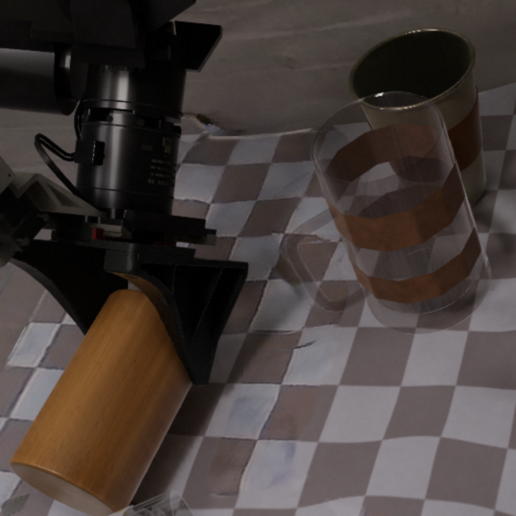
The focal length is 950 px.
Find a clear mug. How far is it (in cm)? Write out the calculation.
Pixel: (365, 163)
Endpoints: (340, 108), (411, 334)
Apparent size = √((411 − 340)² + (334 − 108)²) = 237 px
Physical size ≈ 14.5 cm
Depth = focal length × physical size ÷ apparent size = 950 × 14.5 ÷ 237 = 58.1 cm
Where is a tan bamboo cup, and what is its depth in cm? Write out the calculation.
Pixel: (130, 420)
Endpoints: (61, 374), (164, 435)
Apparent size = √((164 − 61)² + (435 − 374)²) = 120 px
Physical size ≈ 7.0 cm
Depth = focal length × physical size ÷ apparent size = 950 × 7.0 ÷ 120 = 55.4 cm
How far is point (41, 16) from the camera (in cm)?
52.2
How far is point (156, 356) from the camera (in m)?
0.55
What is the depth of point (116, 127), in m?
0.53
